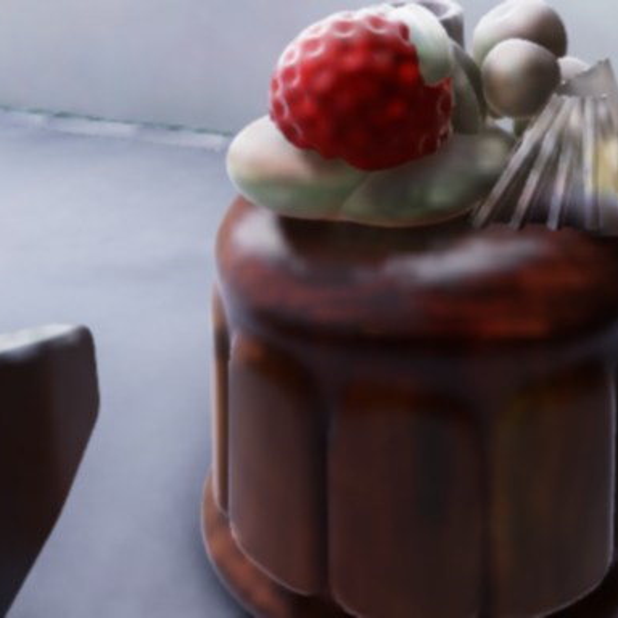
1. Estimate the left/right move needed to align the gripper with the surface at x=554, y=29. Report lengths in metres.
right 0.007 m
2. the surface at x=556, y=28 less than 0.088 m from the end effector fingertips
yes
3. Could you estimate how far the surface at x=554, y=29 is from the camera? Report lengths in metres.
approximately 0.099 m
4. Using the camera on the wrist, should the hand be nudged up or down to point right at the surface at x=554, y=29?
up
